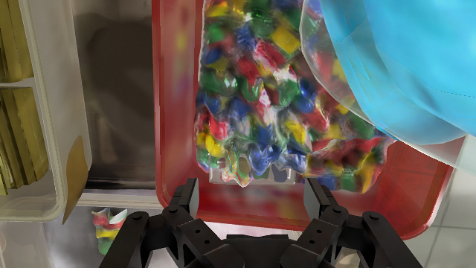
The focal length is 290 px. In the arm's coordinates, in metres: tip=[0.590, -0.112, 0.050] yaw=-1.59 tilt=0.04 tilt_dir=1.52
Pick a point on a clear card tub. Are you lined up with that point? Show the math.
Clear card tub: at (46, 40)
Where the gripper would land: (250, 166)
Offset right in the picture ≈ -0.137 m
Offset up in the picture ≈ 0.102 m
Picture right, in the arm's axes = (cos(yaw), sin(yaw)) = (cos(-1.59), sin(-1.59)) = (-0.019, -1.000)
Picture up, in the arm's axes = (-sin(yaw), cos(yaw)) = (1.000, -0.019)
Move = offset right × picture right + offset up × picture up = -0.137 × (-0.019, -1.000) + 0.102 × (1.000, -0.019) = (0.105, 0.135) m
Target = tip + move = (0.590, -0.112) + (0.105, 0.135) = (0.695, 0.023) m
Distance to move = √(0.105² + 0.135²) = 0.171 m
Lined up (within 0.02 m)? 0.171 ≥ 0.02, so no
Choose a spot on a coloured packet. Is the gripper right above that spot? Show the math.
Coloured packet: at (275, 125)
Where the gripper would land: (250, 166)
Offset right in the picture ≈ 0.019 m
Offset up in the picture ≈ 0.037 m
Picture right, in the arm's axes = (cos(yaw), sin(yaw)) = (cos(-1.59), sin(-1.59)) = (-0.019, -1.000)
Picture up, in the arm's axes = (-sin(yaw), cos(yaw)) = (1.000, -0.019)
Move = offset right × picture right + offset up × picture up = 0.019 × (-0.019, -1.000) + 0.037 × (1.000, -0.019) = (0.037, -0.020) m
Target = tip + move = (0.590, -0.112) + (0.037, -0.020) = (0.627, -0.132) m
Distance to move = √(0.037² + (-0.020)²) = 0.042 m
Lined up (within 0.02 m)? 0.042 ≥ 0.02, so no
